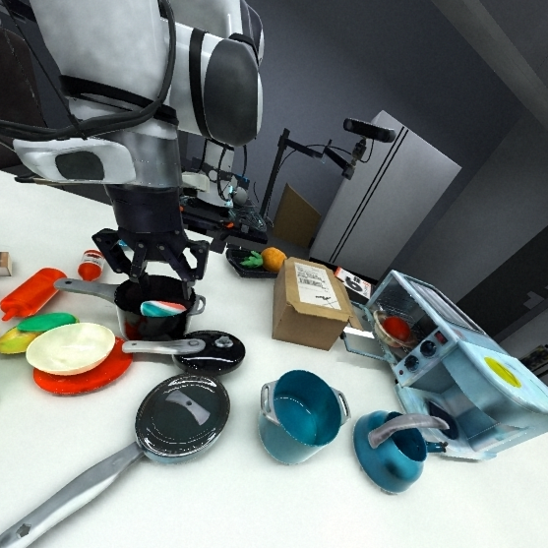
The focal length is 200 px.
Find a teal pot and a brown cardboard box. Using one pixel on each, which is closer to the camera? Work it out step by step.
Teal pot: pixel (303, 398), depth ≈ 38.5 cm
Brown cardboard box: pixel (302, 311), depth ≈ 42.4 cm
Compare the depths: 38.5 < 42.4
Closer: teal pot
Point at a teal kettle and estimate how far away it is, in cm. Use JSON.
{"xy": [395, 436], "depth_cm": 41.4}
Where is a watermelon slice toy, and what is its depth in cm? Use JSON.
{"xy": [150, 308], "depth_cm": 30.7}
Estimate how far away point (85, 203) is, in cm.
60.6
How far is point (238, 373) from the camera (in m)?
0.386
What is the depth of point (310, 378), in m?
0.358
